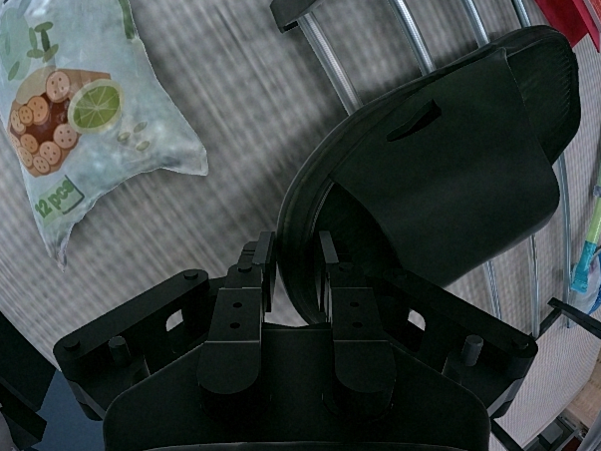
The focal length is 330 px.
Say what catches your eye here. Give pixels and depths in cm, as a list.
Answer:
- shoe rack (290,2): 13.3 cm

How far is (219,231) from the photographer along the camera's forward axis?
0.20 meters

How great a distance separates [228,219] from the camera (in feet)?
0.64

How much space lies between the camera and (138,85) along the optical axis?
0.13m

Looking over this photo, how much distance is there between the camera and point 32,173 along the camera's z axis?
0.13 m

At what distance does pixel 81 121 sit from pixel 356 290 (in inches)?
5.08

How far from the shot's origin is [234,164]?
0.18 metres

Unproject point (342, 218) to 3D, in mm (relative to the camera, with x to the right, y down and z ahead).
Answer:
(21, -4, 162)

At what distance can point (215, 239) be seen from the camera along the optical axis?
0.20 meters

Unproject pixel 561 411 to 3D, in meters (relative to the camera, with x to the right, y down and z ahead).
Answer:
(0.710, 0.508, 0.604)

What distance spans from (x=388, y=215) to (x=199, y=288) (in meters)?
0.08

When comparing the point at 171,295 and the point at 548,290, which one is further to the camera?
the point at 548,290

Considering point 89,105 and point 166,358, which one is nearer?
point 166,358

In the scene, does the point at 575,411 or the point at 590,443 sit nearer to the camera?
the point at 590,443

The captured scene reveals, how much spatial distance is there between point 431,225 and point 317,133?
89mm

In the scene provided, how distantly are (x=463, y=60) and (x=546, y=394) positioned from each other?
68.0cm

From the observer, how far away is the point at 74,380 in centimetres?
6.6

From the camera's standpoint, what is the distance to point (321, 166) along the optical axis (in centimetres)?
14.4
